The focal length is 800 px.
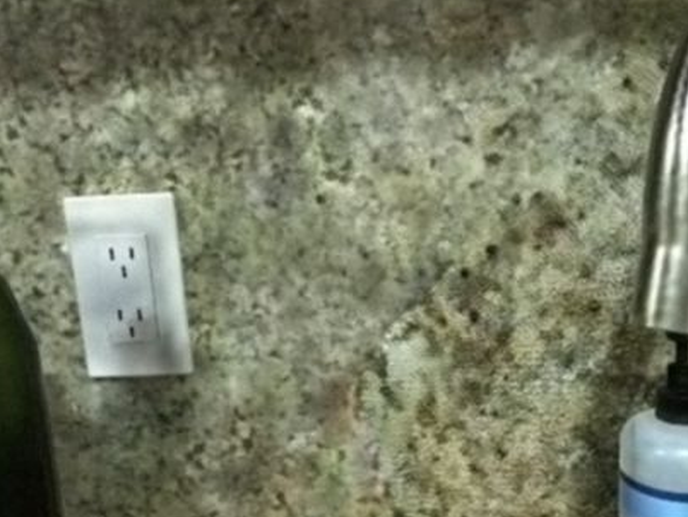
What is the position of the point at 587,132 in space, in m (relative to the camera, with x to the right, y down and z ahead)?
(0.140, -0.072, 0.452)

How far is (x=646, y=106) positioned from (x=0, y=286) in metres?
0.347

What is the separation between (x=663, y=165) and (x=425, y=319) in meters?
0.242

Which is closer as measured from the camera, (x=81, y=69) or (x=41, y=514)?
(x=41, y=514)

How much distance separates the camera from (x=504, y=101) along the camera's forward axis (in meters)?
0.455

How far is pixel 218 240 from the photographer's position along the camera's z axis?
1.611 feet

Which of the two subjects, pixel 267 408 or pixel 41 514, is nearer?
pixel 41 514

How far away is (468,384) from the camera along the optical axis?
1.601 ft

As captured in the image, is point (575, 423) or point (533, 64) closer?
point (533, 64)

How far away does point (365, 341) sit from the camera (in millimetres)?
491

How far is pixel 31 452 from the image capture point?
36.0cm

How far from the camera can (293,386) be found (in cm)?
50.2

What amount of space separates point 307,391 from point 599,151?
22.9 cm

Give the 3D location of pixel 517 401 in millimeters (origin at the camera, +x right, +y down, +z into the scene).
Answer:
(108, 89, 486)

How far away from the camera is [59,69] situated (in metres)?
0.484

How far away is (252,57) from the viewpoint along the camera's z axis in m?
0.468

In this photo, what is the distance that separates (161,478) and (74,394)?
78mm
